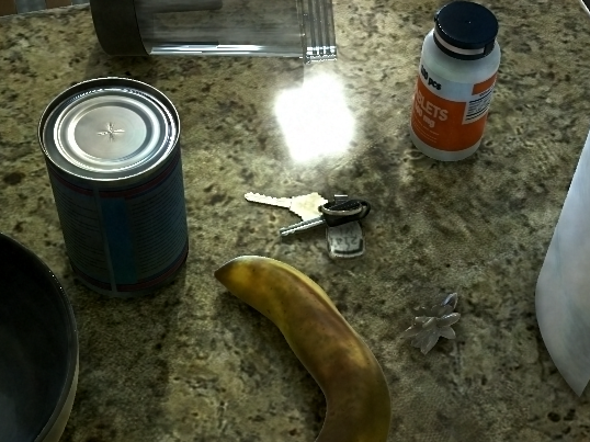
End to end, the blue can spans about 13 cm.
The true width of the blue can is 7 cm.
